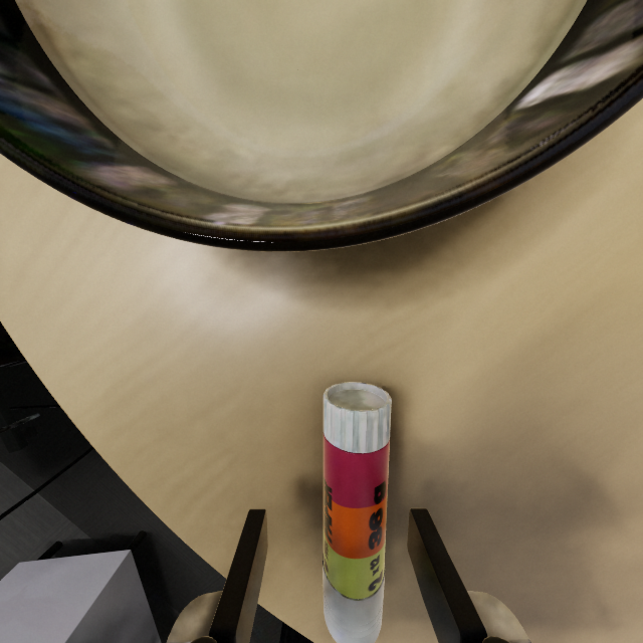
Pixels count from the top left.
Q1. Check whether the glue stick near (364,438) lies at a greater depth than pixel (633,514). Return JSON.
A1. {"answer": false}

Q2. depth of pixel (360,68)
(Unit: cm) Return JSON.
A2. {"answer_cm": 8}

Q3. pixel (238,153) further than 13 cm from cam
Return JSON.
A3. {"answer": false}

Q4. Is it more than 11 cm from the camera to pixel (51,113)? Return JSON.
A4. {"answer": false}

